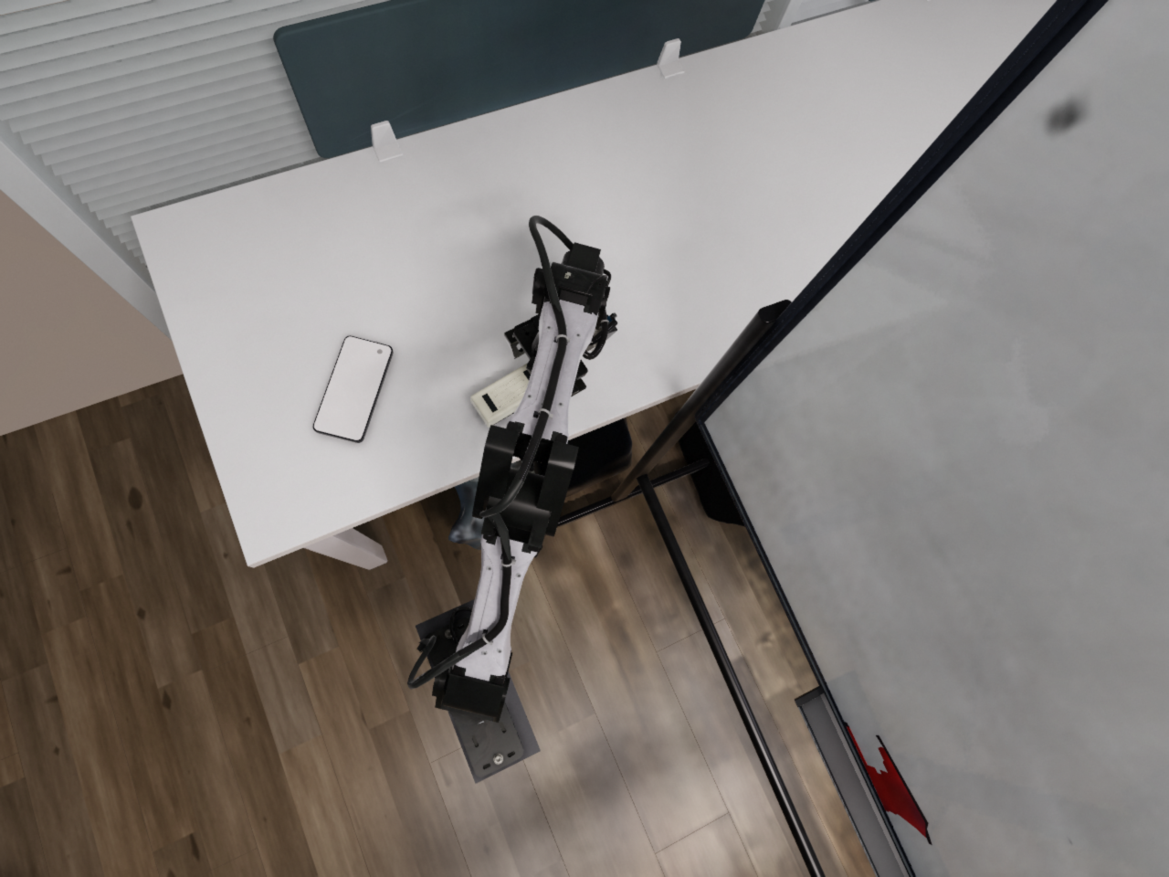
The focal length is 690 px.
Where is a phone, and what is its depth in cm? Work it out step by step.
Location: (346, 378)
Endpoints: (336, 437), (369, 340)
Span in pixels = √((369 − 336)² + (437 − 340)²) = 102 px
Real span ≈ 15.9 cm
Distance = focal length × real span / span in pixels = 690 × 15.9 / 102 = 107.6 cm
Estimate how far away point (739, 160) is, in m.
1.251
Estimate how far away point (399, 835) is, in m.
1.572
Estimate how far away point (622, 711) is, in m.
1.698
